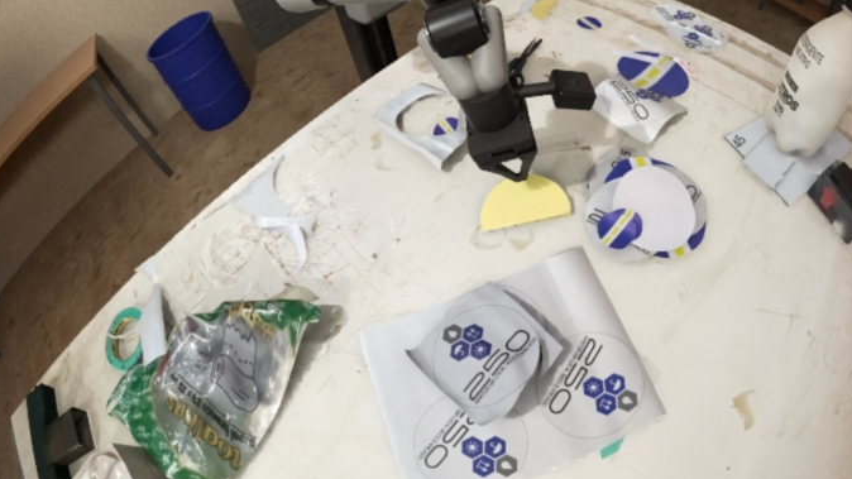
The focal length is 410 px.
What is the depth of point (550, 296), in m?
0.463
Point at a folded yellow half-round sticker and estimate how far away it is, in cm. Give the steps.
Location: (512, 200)
Endpoints: (481, 207), (565, 192)
Span in the image = sqrt((565 - 481)**2 + (207 - 192)**2) = 85 px
Physical span ~ 11.1 cm
Distance = focal length * physical span / span in the image = 410 * 11.1 / 85 = 53.5 cm
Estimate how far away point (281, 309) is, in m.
0.440
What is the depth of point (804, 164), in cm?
50.2
